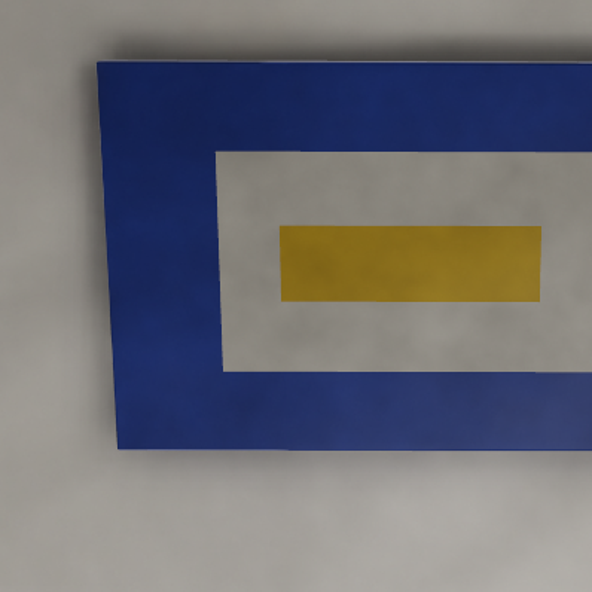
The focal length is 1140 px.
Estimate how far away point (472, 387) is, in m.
0.13
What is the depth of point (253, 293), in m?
0.13
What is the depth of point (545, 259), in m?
0.13
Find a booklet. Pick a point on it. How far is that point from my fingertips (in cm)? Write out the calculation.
Where the fingertips would meet: pixel (406, 442), depth ≈ 10.3 cm
Booklet: pixel (562, 281), depth ≈ 13.2 cm
Forward = object depth − fingertip depth = 13.2 − 10.3 = 2.9 cm
Right of the fingertips ≈ 1.7 cm
Down from the fingertips ≈ -1.3 cm
Distance = √(forward² + right² + down²) = √(2.9² + 1.7² + (-1.3)²) = 3.6 cm
